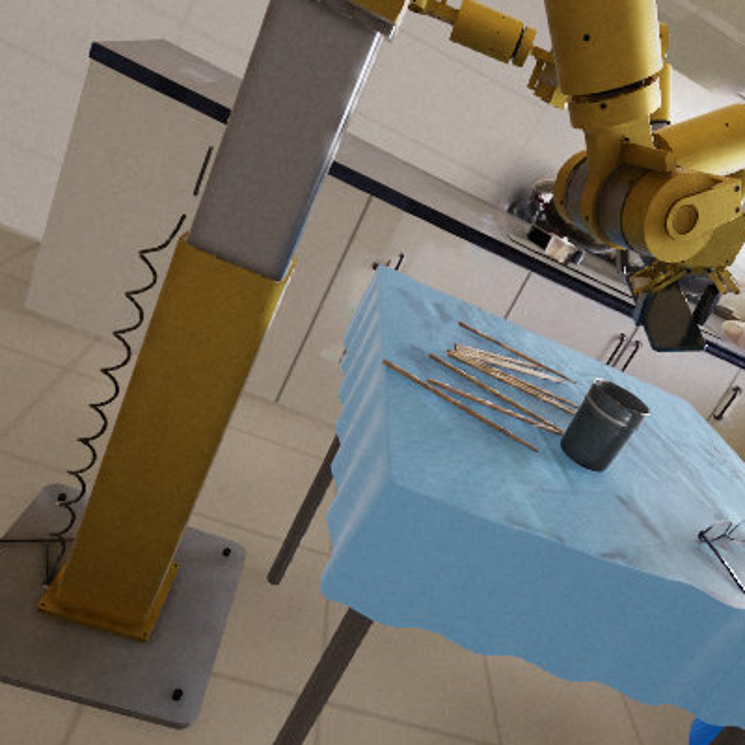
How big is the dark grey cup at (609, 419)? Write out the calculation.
Real span ≈ 12.6 cm
Edges: (582, 467), (626, 389)
Apparent span = sqrt((626 - 582)^2 + (467 - 389)^2) = 90 px
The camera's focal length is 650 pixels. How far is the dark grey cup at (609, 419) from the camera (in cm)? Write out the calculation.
Distance from the camera = focal length * real span / apparent span = 650 * 12.6 / 90 = 91.0 cm
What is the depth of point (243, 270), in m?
0.924
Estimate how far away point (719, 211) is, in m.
0.532
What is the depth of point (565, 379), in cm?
113.3
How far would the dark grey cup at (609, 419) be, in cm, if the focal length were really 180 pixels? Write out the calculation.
Distance from the camera = focal length * real span / apparent span = 180 * 12.6 / 90 = 25.2 cm
